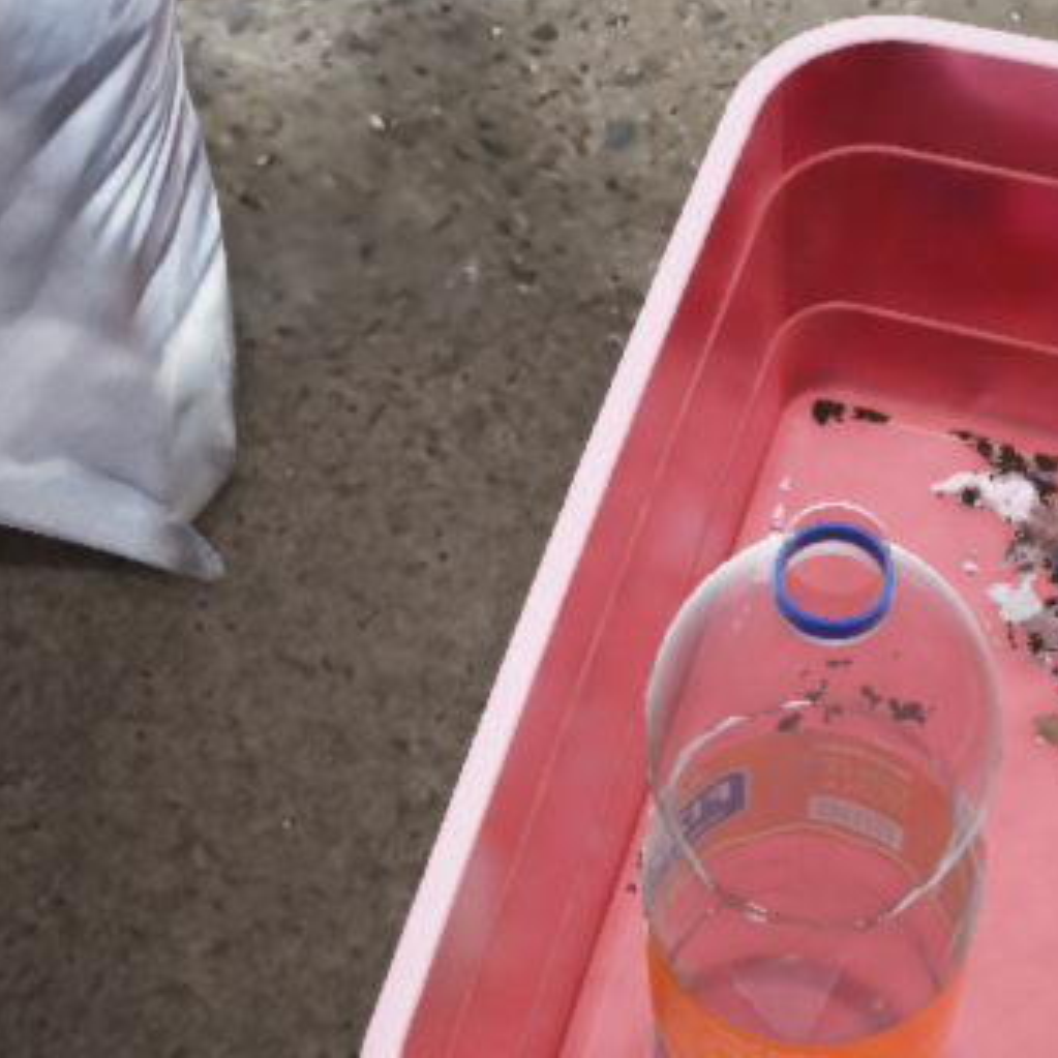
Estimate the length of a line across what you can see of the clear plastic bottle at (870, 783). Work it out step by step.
Physical size: about 9.1 cm
Edge pixels: (648, 776), (992, 788)
Size in pixels = sqrt((992 - 648)^2 + (788 - 776)^2) = 344 px
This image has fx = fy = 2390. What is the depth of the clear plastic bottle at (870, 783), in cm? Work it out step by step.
Distance = focal length * physical size / size in pixels = 2390 * 9.1 / 344 = 63.2 cm
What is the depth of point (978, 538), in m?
1.01
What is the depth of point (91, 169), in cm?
93.7
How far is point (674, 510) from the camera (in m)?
0.89
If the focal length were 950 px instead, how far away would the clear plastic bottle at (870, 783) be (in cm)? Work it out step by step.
Distance = focal length * physical size / size in pixels = 950 * 9.1 / 344 = 25.1 cm
